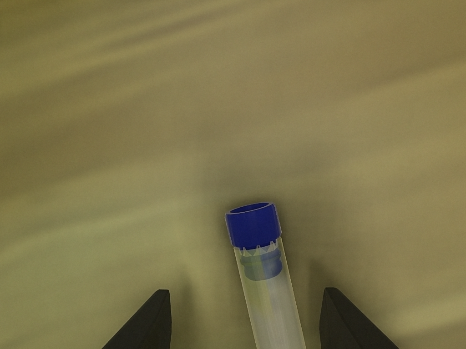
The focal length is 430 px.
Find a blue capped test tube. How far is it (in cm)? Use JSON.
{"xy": [284, 319], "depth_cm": 12.6}
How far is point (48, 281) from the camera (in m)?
0.144
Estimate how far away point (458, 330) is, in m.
0.140
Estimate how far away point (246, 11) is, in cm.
13.7
